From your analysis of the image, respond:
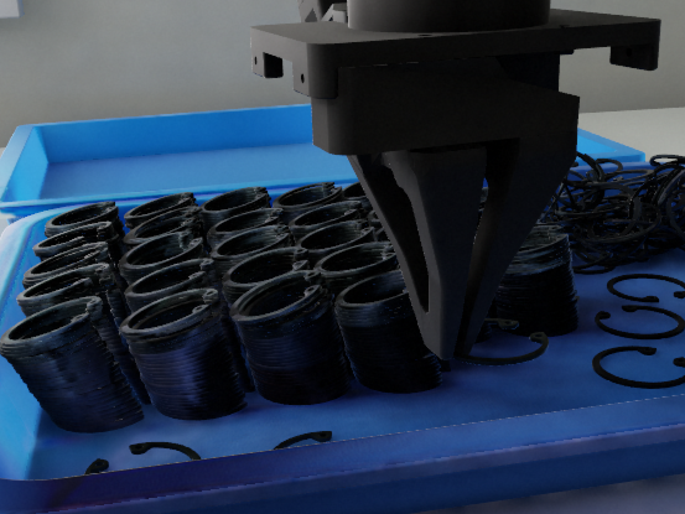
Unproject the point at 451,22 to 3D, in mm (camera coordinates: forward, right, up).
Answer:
(251, 28, 60)

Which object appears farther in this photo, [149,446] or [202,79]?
[202,79]

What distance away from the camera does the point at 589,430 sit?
25.6cm

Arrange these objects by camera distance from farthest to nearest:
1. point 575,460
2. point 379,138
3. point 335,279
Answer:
point 335,279 > point 575,460 > point 379,138

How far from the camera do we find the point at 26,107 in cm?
86.6

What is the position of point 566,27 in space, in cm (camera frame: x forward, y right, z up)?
(25.5, 5.8, 6.0)

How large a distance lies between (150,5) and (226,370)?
23.32 inches

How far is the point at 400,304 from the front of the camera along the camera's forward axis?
0.342 meters

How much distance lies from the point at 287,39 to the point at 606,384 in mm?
179

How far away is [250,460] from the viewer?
24.8 centimetres

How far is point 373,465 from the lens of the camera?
0.244 meters

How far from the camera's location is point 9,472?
29.2cm

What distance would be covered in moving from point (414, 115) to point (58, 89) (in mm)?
682

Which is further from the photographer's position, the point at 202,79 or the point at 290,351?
the point at 202,79

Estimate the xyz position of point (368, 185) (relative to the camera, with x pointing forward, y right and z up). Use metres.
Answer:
(0.304, 0.008, 0.022)

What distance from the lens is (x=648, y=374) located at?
1.171 ft

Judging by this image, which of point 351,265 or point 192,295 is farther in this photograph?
point 351,265

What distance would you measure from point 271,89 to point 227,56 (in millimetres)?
49

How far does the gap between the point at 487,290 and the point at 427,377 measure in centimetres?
7.1

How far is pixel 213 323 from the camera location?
0.332 m

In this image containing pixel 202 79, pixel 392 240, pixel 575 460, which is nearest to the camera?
pixel 575 460

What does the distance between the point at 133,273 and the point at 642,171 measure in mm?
265

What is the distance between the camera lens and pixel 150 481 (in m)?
0.240
